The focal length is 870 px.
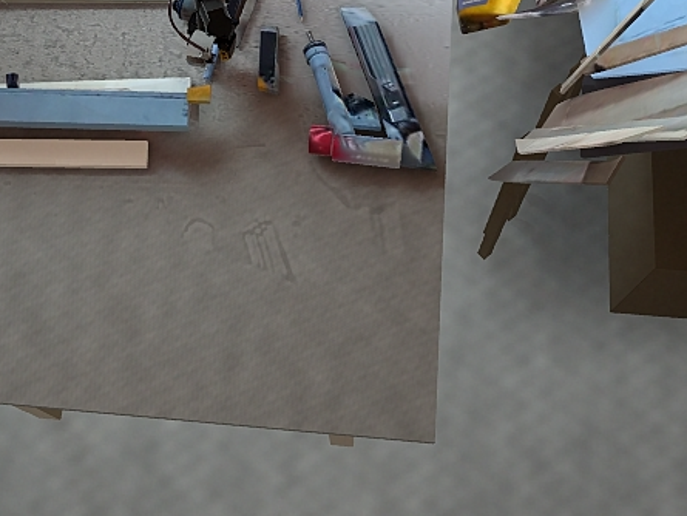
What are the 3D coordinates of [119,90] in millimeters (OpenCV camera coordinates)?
(-509, -381, 1968)

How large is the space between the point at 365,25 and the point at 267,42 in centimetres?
23.2

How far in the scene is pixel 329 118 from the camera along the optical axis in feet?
6.38

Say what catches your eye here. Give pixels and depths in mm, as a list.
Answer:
- nail gun (411, 141): 1938 mm
- blue-grey rail (37, 113): 1918 mm

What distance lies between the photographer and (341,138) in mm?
1908

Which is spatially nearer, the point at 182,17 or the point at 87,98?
the point at 87,98

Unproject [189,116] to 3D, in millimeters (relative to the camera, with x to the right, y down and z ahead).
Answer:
(-344, -315, 1932)

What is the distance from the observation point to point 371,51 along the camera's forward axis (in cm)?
201.8

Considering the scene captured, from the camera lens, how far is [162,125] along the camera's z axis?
190.9 centimetres

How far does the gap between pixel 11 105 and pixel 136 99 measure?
0.920ft

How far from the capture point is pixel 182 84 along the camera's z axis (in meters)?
2.01

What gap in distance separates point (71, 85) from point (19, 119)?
16.1cm

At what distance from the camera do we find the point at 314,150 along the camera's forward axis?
1921 millimetres

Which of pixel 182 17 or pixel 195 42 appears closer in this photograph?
pixel 195 42

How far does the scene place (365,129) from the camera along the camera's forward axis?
1958 mm

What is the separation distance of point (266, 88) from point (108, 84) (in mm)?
368

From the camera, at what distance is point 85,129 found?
1.94 meters
